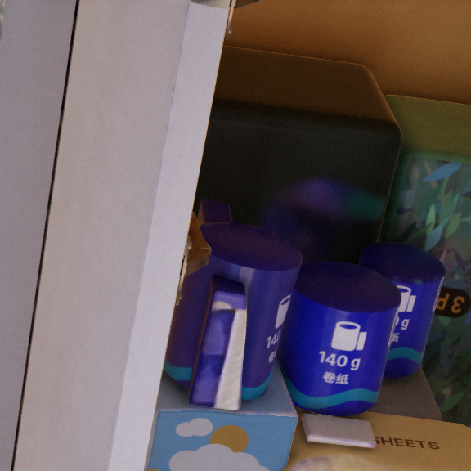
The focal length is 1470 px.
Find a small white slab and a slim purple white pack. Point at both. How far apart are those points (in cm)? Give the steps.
Small white slab: at (334, 426), depth ≈ 135.1 cm
Slim purple white pack: at (204, 387), depth ≈ 128.1 cm
Gap across the image ≈ 13.0 cm
Depth gap = 135.1 - 128.1 = 7.0 cm
Distance = sqrt(gap across the image^2 + depth gap^2) = sqrt(13.0^2 + 7.0^2) = 14.8 cm
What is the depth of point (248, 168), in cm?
149.5
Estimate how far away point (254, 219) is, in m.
1.519
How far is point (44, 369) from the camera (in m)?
1.226
